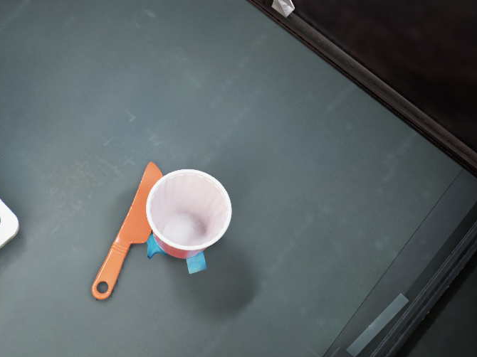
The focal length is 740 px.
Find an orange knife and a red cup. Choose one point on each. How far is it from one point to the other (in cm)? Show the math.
Orange knife: at (137, 232), depth ≈ 96.9 cm
Red cup: at (183, 227), depth ≈ 97.7 cm
Gap across the image ≈ 6.1 cm
Depth gap = 97.7 - 96.9 = 0.8 cm
Distance = √(gap across the image² + depth gap²) = √(6.1² + 0.8²) = 6.2 cm
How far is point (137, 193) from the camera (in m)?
0.986
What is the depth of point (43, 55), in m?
1.047
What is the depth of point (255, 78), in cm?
105.6
